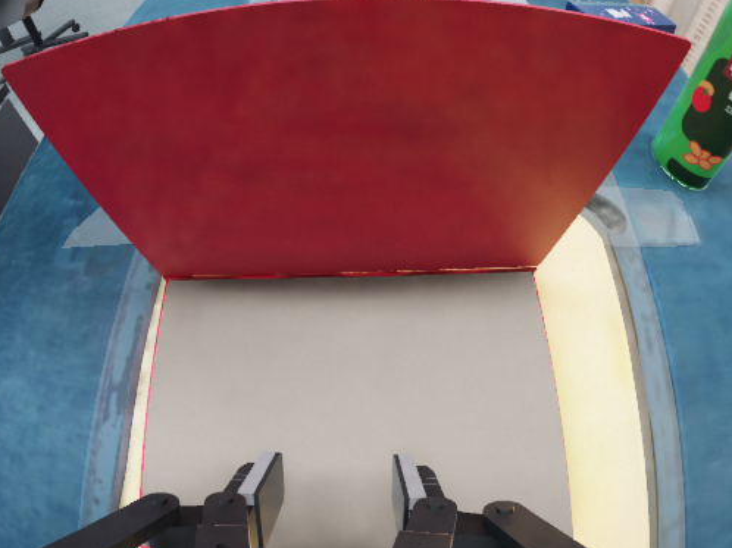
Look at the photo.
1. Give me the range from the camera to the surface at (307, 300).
The camera is 227 millimeters from the surface at (307, 300).
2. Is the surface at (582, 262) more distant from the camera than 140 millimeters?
Yes.
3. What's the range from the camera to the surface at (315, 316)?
I'd estimate 223 millimeters.
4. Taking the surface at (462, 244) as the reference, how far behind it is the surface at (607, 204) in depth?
The surface at (607, 204) is 63 millimeters farther back.
